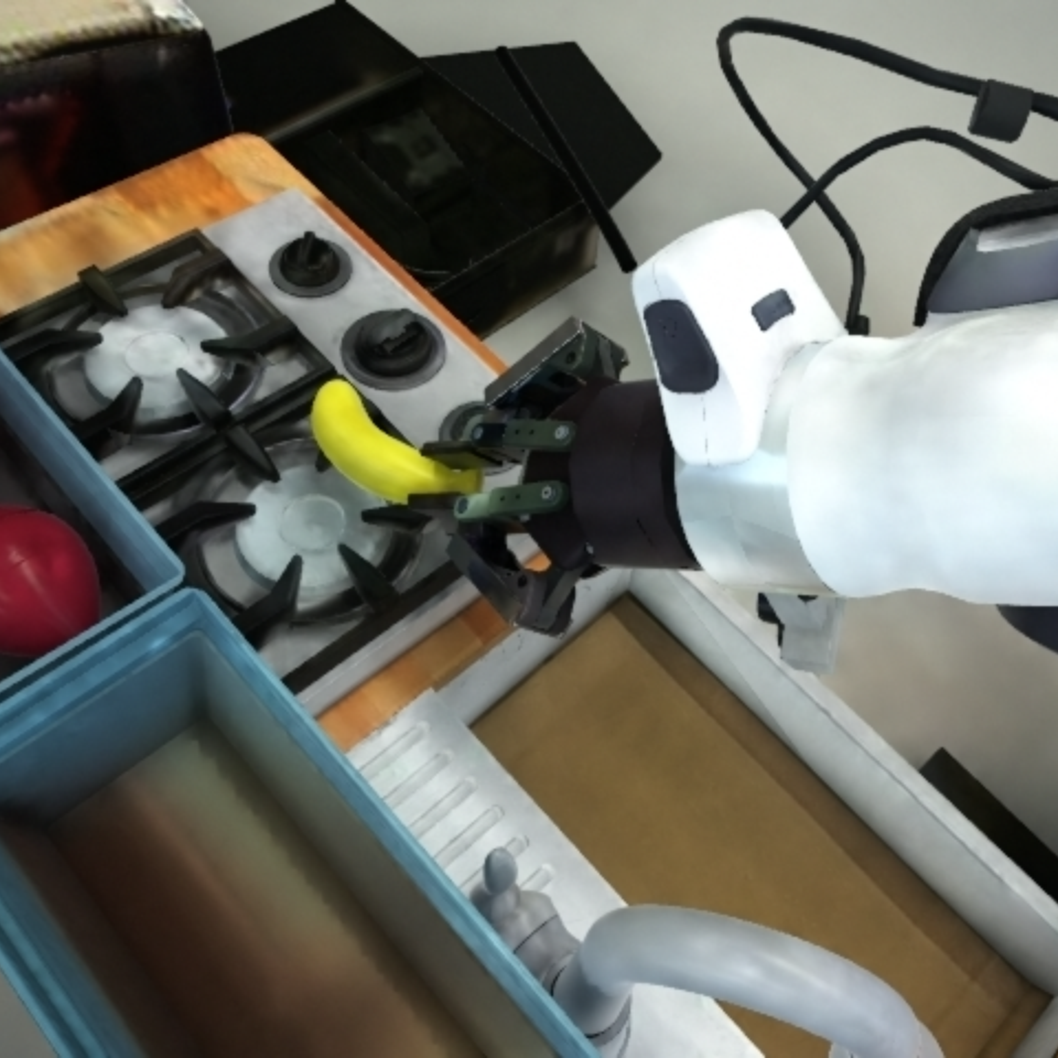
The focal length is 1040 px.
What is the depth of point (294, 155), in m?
1.384
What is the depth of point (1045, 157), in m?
1.739
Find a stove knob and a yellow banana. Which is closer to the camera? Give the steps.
Stove knob: at (384, 333), depth ≈ 57.5 cm
Yellow banana: at (360, 452), depth ≈ 48.0 cm
Compare the depths: 48.0 < 57.5
Closer: yellow banana
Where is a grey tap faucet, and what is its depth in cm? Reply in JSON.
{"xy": [867, 1012], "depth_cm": 26.1}
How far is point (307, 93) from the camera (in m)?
1.392
